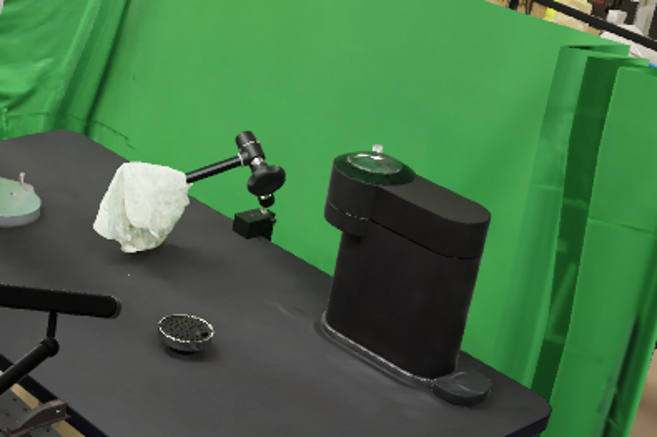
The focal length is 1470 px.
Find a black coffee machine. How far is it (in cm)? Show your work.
Pixel: (426, 281)
Edges: (405, 164), (405, 380)
Apparent size = 380 − 164 = 216 px
True size ≈ 34.8 cm
Distance from the camera = focal length × true size / apparent size = 1470 × 34.8 / 216 = 236.8 cm
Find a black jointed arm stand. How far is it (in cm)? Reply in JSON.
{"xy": [263, 185], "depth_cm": 258.0}
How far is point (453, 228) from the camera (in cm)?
226.0
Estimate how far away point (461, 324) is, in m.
2.339
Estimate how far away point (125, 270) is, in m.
2.604
